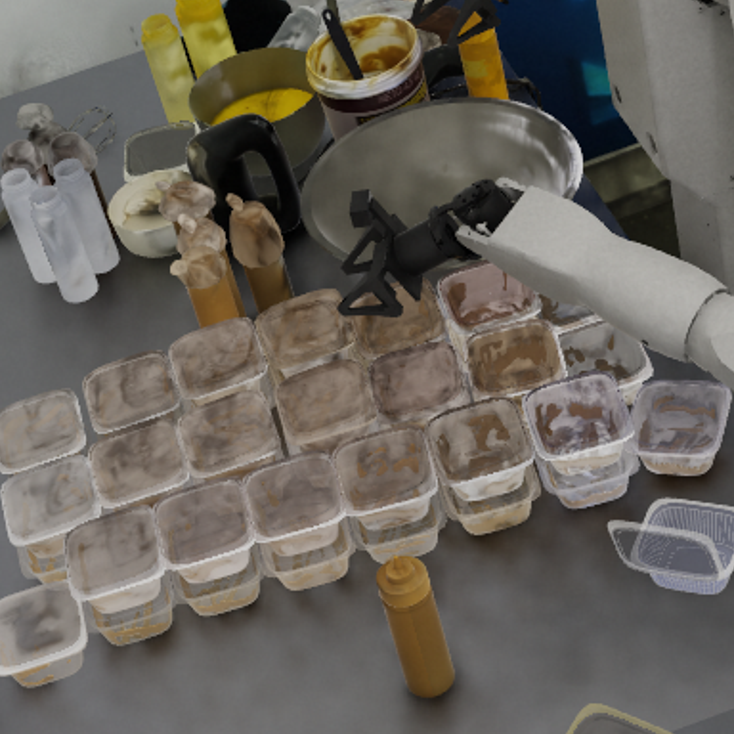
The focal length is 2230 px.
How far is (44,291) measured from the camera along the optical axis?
327.0 cm

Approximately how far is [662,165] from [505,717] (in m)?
0.710

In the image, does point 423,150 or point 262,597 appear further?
point 423,150

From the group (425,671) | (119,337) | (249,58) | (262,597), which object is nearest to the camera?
(425,671)

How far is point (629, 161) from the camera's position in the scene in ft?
14.517

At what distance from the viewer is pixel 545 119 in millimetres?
3120

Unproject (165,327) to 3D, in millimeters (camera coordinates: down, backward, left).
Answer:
(-55, -3149, 285)

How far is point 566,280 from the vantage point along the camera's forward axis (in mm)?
2566

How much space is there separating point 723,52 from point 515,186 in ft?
0.961

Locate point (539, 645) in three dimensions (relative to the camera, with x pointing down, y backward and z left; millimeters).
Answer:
(320, -2575, -199)

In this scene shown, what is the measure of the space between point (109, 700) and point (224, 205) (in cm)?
84.2

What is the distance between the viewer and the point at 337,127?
3.263 metres

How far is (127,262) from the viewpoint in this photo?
10.763 feet

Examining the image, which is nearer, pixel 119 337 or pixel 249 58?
pixel 119 337

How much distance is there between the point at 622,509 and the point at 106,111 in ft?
4.224

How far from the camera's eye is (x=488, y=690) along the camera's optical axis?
8.335 feet

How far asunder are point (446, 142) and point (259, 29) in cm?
53.4

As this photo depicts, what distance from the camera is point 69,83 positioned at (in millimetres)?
3679

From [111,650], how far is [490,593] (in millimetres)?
466

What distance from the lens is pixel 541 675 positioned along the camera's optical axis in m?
2.541

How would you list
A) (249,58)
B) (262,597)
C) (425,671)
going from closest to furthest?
(425,671)
(262,597)
(249,58)

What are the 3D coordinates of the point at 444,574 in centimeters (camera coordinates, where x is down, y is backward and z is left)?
(25.0, -268.8, -9.3)

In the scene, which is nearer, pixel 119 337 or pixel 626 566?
pixel 626 566
